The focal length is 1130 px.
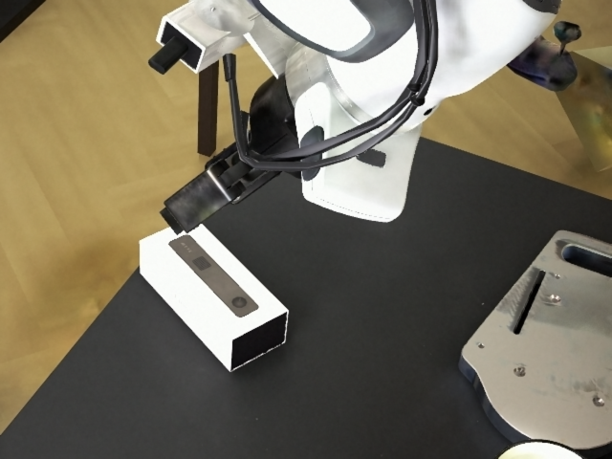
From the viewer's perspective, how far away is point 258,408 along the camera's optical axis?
101.3cm

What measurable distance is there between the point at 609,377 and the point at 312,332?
280 millimetres

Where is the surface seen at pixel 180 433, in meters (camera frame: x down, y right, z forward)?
(0.178, -0.110, 0.986)

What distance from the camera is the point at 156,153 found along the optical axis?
7.895 ft

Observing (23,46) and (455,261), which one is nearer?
(455,261)

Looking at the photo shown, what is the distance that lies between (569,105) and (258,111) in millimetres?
1704

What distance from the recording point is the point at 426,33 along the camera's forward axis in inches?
22.64

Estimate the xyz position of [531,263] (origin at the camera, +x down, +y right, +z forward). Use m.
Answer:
(0.035, 0.235, 1.180)

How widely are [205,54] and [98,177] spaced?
1706 mm

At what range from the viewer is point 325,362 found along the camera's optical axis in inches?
41.66

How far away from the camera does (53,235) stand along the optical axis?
86.60 inches

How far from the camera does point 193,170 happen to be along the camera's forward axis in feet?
7.793

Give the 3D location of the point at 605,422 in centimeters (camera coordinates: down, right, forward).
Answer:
(17.2, 26.7, 100.8)

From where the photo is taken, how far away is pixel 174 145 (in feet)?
7.972

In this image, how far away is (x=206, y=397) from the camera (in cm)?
101.7

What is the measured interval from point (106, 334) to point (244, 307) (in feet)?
0.443

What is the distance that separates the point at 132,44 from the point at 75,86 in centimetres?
21.2

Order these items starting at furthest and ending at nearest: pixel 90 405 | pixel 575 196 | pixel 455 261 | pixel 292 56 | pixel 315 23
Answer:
pixel 575 196
pixel 455 261
pixel 90 405
pixel 292 56
pixel 315 23

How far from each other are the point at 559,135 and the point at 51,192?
1.136 m

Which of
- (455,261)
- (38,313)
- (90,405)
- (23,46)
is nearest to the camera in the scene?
(90,405)

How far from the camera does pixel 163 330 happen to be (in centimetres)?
107.1

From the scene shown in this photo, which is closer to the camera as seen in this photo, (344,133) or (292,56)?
(344,133)

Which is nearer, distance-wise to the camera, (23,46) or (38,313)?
(38,313)
